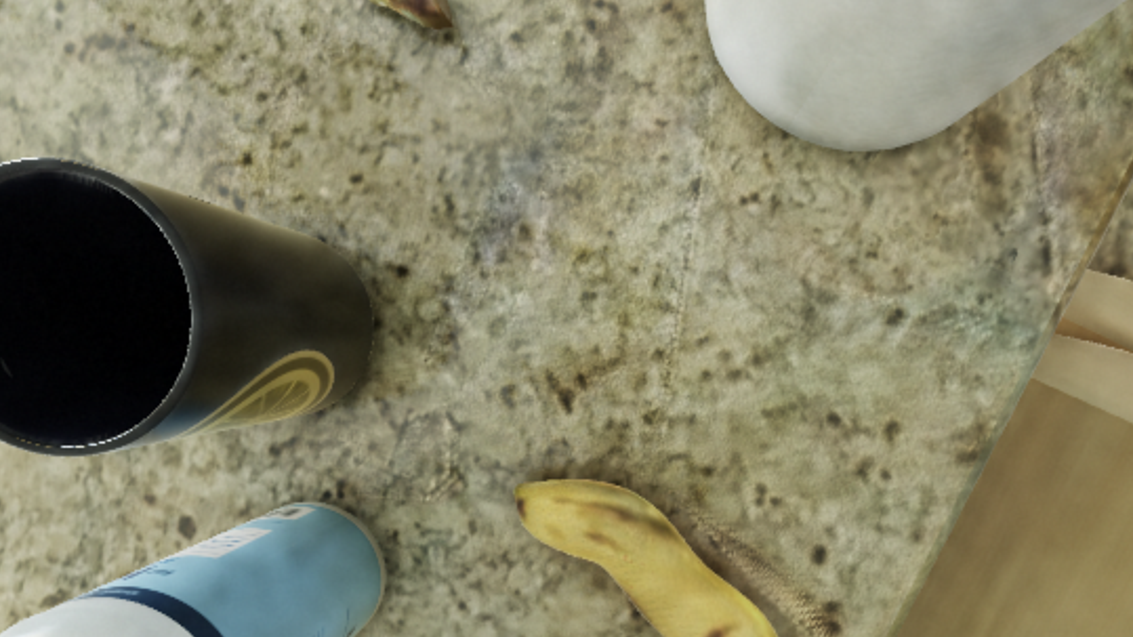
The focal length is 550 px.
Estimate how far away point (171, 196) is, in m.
0.16
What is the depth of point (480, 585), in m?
0.26
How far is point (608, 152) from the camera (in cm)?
24.3
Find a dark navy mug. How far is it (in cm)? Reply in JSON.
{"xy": [99, 316], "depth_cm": 20.4}
